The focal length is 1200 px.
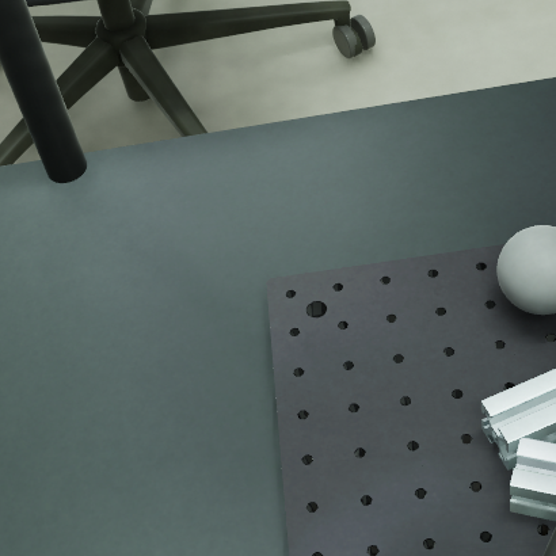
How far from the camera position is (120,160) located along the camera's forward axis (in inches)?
29.25

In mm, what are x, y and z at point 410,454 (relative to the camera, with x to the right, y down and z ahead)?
(63, 84, 573)

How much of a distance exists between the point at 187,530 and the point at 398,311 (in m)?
0.156

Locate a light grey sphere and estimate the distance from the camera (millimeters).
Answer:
(543, 263), 574 millimeters

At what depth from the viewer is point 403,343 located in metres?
0.613

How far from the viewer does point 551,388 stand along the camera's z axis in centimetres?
55.5

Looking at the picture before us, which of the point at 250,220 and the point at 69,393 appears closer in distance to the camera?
the point at 69,393

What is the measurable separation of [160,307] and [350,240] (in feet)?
0.370

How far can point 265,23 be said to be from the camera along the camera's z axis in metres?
1.914

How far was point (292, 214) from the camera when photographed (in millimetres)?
694

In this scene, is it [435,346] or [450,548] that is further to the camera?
[435,346]

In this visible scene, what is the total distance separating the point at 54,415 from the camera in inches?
24.84

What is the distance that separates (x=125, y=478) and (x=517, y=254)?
22.3 cm

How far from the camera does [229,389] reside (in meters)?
0.625

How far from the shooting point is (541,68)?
6.280 ft

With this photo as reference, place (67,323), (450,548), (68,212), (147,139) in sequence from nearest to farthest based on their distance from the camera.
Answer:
(450,548) → (67,323) → (68,212) → (147,139)

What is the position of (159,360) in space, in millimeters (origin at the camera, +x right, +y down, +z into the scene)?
(-64, 44, 644)

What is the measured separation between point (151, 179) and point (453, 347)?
0.227m
